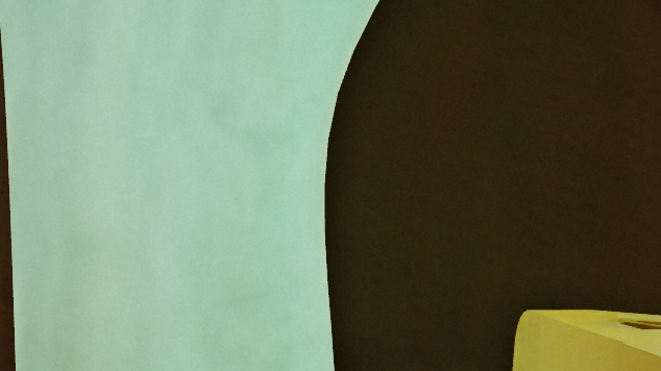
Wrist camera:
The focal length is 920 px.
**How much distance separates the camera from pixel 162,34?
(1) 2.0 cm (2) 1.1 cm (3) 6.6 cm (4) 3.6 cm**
3

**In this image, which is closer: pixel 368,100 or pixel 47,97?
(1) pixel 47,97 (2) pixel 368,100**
1

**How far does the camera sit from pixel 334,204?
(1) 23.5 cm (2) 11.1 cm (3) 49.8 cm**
2

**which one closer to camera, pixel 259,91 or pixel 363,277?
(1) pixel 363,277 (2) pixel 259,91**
2

